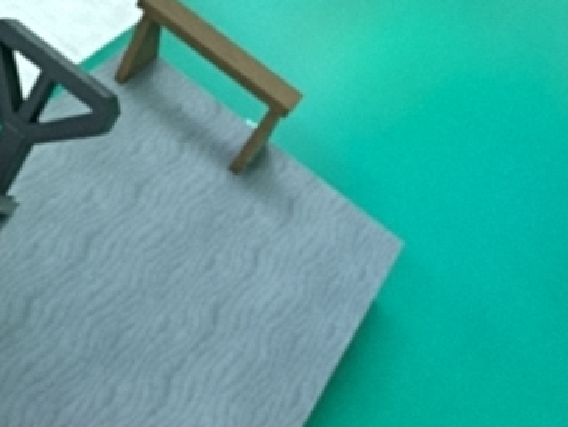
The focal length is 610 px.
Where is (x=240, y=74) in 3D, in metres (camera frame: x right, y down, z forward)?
(-0.034, -0.108, 0.474)

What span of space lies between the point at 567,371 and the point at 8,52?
639 mm

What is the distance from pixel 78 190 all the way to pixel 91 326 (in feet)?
0.357

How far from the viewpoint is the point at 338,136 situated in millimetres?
723

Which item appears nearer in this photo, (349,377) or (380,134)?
(349,377)

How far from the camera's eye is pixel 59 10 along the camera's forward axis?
1731 mm

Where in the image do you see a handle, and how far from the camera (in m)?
(106, 109), 0.231 m

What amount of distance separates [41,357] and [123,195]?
5.57 inches

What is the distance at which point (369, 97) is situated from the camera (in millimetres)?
781

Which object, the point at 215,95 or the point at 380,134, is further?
the point at 380,134

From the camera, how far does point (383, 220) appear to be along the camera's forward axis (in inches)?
26.94

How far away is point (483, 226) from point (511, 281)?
6.8cm

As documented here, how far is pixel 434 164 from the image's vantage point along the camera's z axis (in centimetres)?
76.5

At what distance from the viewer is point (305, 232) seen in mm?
528

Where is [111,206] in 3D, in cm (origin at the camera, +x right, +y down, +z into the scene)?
(-13.4, -0.5, 46.3)

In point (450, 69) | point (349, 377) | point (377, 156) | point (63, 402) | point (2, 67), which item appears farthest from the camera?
point (450, 69)

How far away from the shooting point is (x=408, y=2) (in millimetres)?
929

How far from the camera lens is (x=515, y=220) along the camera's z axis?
77.1 cm
